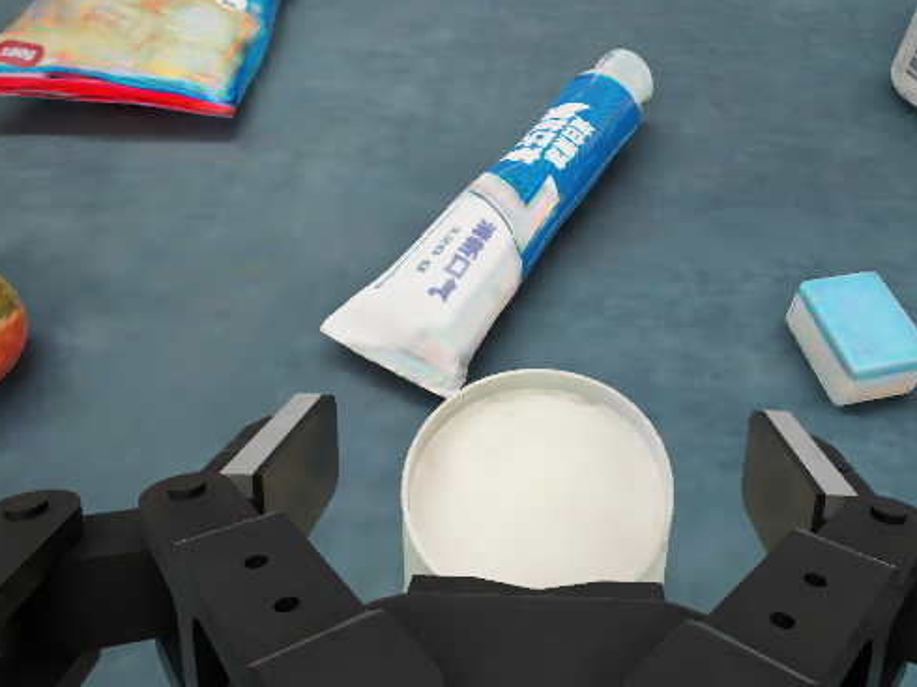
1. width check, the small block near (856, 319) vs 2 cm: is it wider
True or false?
True
